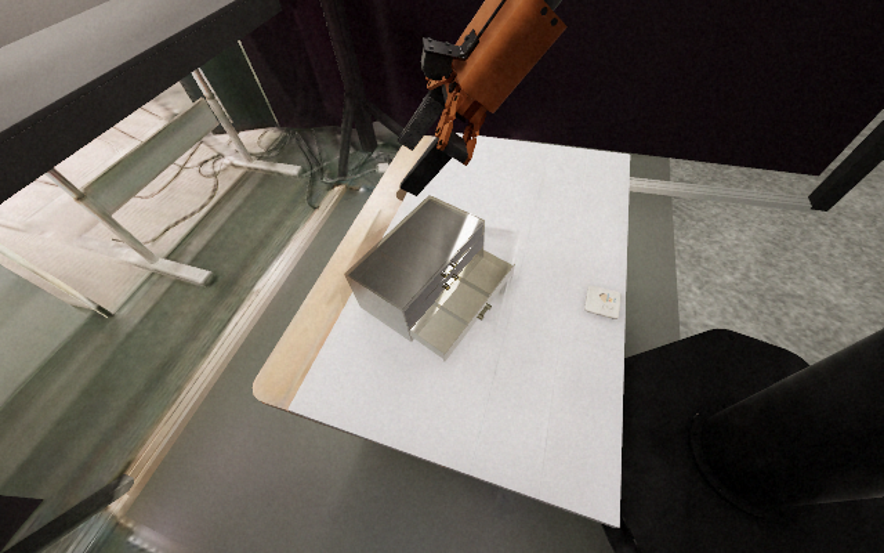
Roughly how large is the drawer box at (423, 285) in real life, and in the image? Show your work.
Physical size ≈ 25.3 cm
Opposite edges: (386, 326), (484, 220)
Apparent size = √((484 - 386)² + (326 - 220)²) = 144 px
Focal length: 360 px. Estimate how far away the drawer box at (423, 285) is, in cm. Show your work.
Depth = focal length · physical size / apparent size = 360 · 25.3 / 144 = 63.2 cm
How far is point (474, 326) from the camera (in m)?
0.63
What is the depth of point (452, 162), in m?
0.91
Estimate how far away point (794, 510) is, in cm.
59.0
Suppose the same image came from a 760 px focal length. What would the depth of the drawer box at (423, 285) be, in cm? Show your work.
Depth = focal length · physical size / apparent size = 760 · 25.3 / 144 = 133.5 cm
